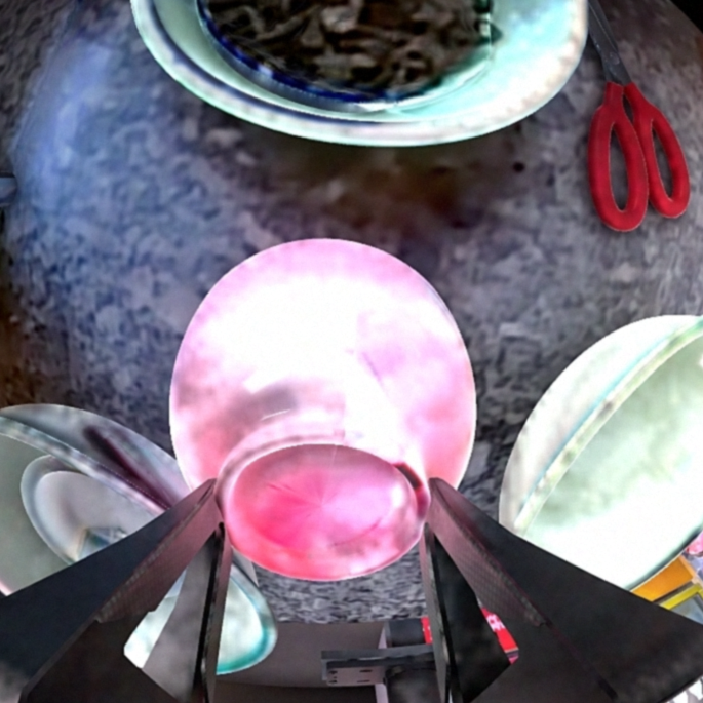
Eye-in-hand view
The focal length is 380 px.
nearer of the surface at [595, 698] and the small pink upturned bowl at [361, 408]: The surface at [595, 698].
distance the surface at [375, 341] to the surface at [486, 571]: 5.7 cm.
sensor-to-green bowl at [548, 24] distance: 10.5 cm.
